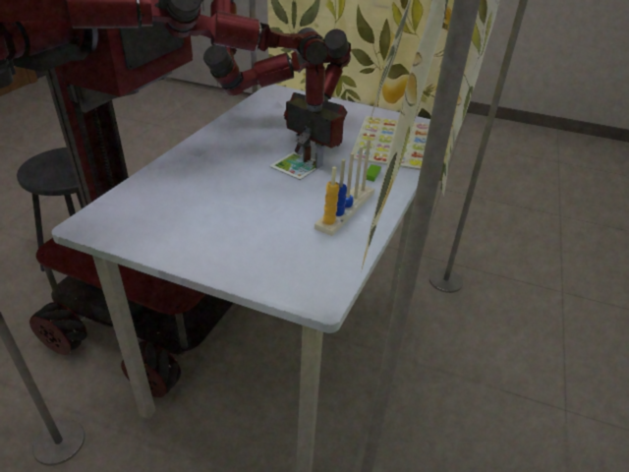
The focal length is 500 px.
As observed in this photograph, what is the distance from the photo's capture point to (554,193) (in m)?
2.713

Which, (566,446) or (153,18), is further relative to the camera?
(566,446)

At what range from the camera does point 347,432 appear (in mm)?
1550

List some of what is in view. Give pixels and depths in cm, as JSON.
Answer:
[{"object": "wooden peg stand", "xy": [365, 193], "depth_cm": 123.3}]

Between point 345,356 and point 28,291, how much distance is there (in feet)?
4.144

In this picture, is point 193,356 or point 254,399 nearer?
point 254,399

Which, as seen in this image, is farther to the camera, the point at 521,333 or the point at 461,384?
the point at 521,333

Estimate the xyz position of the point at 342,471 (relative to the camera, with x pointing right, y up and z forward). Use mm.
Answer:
(81, -682, 1452)

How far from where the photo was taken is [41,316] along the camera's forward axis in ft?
5.291

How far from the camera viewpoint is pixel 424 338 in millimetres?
1862

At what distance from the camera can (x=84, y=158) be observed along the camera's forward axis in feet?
5.017

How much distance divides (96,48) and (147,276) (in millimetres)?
689

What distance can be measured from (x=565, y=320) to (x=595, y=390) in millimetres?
326

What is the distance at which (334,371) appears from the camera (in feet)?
5.672

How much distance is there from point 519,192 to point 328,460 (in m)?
1.857

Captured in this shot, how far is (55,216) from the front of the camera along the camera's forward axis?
2.353 meters

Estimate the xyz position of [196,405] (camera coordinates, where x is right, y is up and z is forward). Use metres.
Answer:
(-0.378, -0.541, 1.600)

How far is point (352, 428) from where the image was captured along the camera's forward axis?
156.2 centimetres
